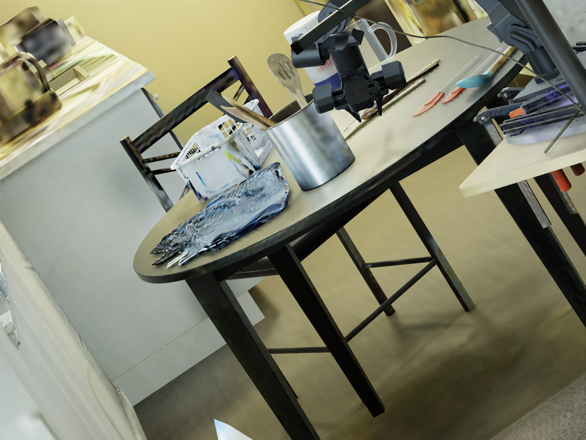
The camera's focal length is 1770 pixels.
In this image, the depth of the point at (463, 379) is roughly 4.43 meters.
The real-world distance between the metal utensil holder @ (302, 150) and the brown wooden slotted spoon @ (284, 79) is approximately 0.19 meters.
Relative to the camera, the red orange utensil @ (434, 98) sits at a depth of 3.72 meters.
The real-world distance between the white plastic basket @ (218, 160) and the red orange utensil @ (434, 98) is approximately 0.61 meters.
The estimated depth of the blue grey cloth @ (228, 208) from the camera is 3.86 meters.
